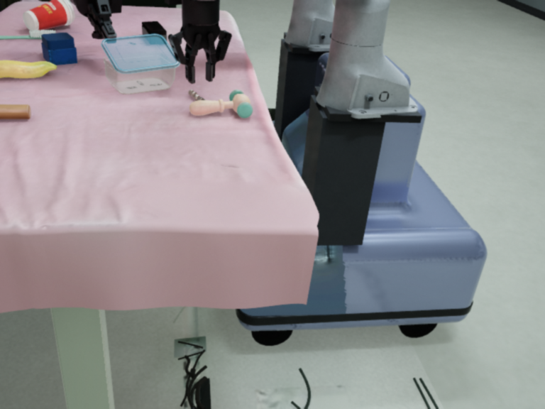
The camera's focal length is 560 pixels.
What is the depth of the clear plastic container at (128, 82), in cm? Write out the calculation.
Real size ≈ 14.4 cm
Edge pixels: (105, 73), (171, 84)
Size in the image = √((171 − 105)² + (84 − 73)²) = 67 px
Distance from the camera = focal length × real size ÷ size in the image = 560 × 14.4 ÷ 67 = 120.4 cm
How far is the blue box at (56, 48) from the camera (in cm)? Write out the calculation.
Real size ≈ 8.0 cm
Edge pixels: (42, 50), (75, 47)
Size in the image = √((75 − 42)² + (50 − 47)²) = 33 px
Distance from the camera = focal length × real size ÷ size in the image = 560 × 8.0 ÷ 33 = 135.8 cm
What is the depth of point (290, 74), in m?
1.66
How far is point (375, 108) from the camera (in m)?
1.21
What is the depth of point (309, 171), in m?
1.33
